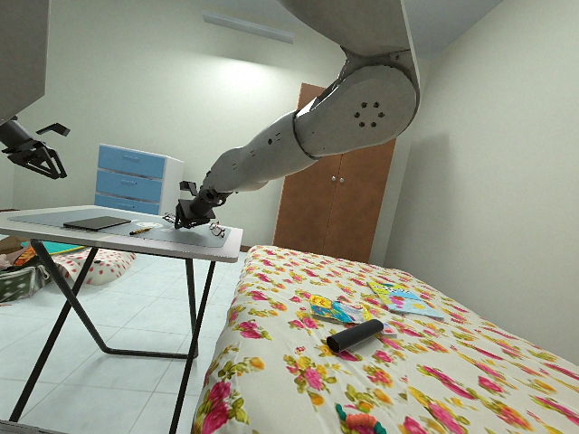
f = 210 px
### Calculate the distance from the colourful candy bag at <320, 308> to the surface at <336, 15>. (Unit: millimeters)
685

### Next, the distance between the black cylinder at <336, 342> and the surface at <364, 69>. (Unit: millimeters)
550

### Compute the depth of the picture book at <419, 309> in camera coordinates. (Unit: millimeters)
908

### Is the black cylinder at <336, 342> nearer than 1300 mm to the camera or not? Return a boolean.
True

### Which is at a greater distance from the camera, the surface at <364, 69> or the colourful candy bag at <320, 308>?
colourful candy bag at <320, 308>

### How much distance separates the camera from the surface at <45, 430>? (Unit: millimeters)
408

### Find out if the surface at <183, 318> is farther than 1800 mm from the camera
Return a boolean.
False

